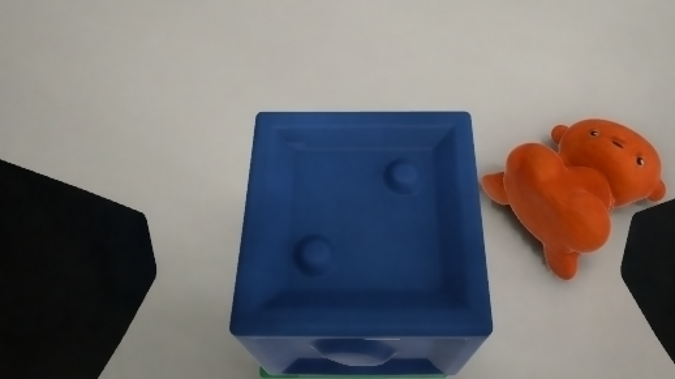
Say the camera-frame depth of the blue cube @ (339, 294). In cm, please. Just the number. 12.0
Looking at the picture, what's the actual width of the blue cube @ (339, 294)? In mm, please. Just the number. 53
